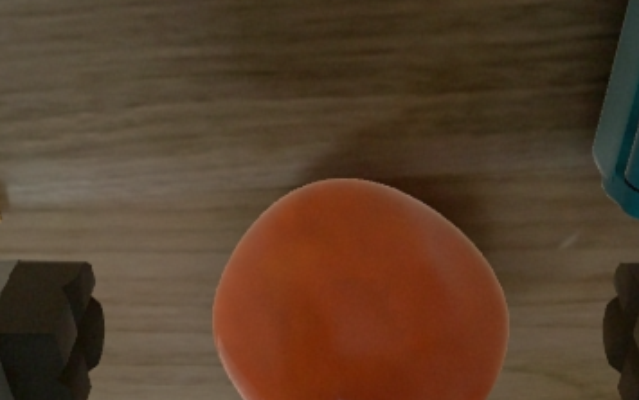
whats closer to the camera the point at 447,323 or the point at 27,179
Answer: The point at 447,323
Tell me how far into the scene the red rounded fruit near 351,285 sits, measured from the camera. (Unit: centimetres)
Answer: 14.1 cm
From the camera, how far is the point at 294,242 in centimetres?
Answer: 15.0 cm
Estimate the true distance between the point at 267,310 and the red rounded fruit near 351,285. (Unit: centimetres)
Answer: 1.9 cm
Please report the distance between the lens and the point at 267,310. (Unit: centimetres)
Answer: 15.2 cm
Is the point at 528,71 nearer than 36 cm to the camera or not? Answer yes or no.
Answer: Yes
What depth would a depth sensor at the camera report for the point at 557,136 in centimetres?
Answer: 17.3 cm
